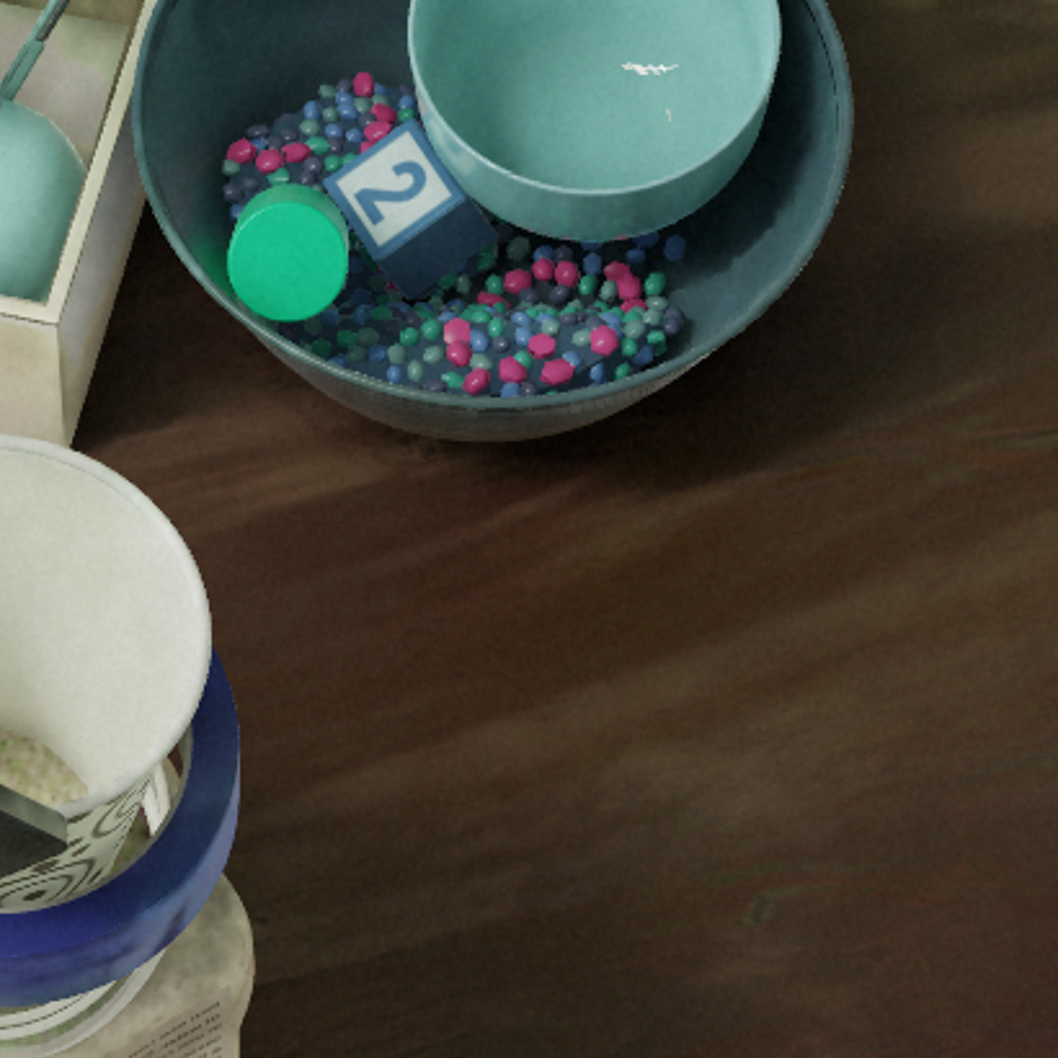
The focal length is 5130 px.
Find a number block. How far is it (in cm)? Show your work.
Position in the image: (409, 218)
Edges: (365, 150), (452, 270)
Span in the image = √((452 - 365)² + (270 - 150)²) = 148 px
Actual span ≈ 3.8 cm
Depth = focal length × actual span / span in the image = 5130 × 3.8 / 148 = 131.7 cm
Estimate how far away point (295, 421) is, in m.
1.287
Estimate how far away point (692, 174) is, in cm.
123.9
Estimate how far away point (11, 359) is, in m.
1.249
